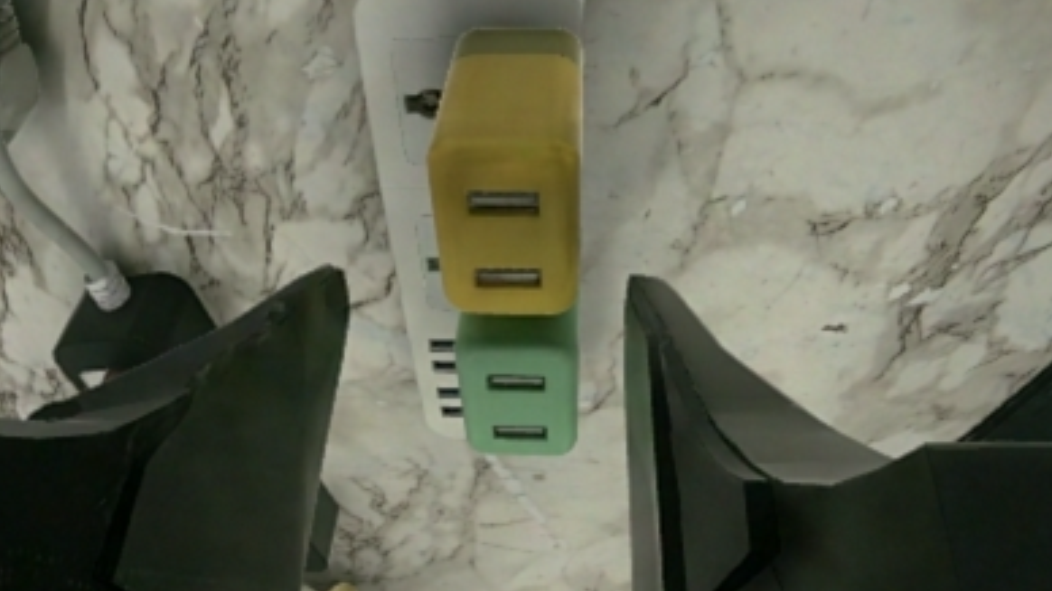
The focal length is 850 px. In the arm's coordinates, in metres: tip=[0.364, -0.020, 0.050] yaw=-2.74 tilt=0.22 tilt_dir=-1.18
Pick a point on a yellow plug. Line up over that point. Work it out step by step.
Yellow plug: pixel (532, 77)
Going straight down, the gripper lands at: (494, 236)
Gap right in the image ≈ 0.006 m
Gap up in the image ≈ 0.019 m
Image right, in the arm's axes = (cos(yaw), sin(yaw)) = (cos(-2.74), sin(-2.74)) = (-0.920, -0.391)
Image up, in the arm's axes = (-sin(yaw), cos(yaw)) = (0.391, -0.920)
Move = gap right × image right + gap up × image up = 0.006 × (-0.920, -0.391) + 0.019 × (0.391, -0.920) = (0.002, -0.020) m
Goal = tip + move = (0.364, -0.020) + (0.002, -0.020) = (0.366, -0.040) m
Distance to move = √(0.002² + (-0.020)²) = 0.02010 m
Lined up already (within 0.02 m)? 0.02010 ≥ 0.02, so no
